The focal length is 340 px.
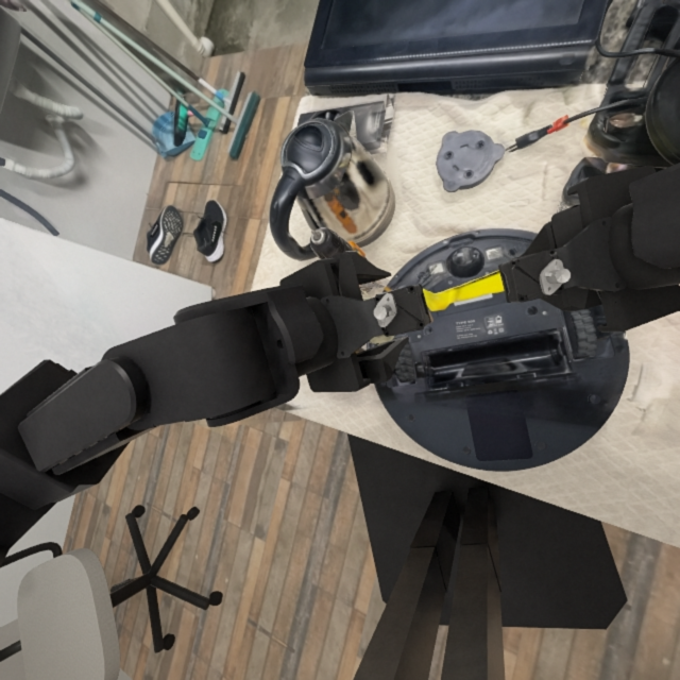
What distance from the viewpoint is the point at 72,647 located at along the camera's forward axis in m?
1.172

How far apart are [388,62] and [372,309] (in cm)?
57.9

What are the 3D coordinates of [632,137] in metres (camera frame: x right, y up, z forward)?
(0.386, 0.267, 0.453)

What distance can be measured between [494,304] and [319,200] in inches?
11.33

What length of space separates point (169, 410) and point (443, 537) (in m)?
0.706

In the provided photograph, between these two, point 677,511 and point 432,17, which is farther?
point 432,17

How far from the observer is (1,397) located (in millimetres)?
274

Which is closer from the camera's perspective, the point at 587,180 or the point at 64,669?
the point at 587,180

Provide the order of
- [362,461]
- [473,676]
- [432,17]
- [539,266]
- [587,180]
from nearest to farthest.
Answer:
[539,266]
[587,180]
[473,676]
[432,17]
[362,461]

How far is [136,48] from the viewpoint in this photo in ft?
4.697

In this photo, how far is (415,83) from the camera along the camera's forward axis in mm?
581

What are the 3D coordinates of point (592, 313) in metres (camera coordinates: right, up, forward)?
(0.302, 0.031, 0.411)

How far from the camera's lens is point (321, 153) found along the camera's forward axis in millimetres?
455

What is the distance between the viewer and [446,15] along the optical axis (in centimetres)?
54.8

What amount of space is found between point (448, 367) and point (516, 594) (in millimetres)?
771

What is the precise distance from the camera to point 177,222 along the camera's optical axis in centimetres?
182.6

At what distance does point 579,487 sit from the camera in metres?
0.463
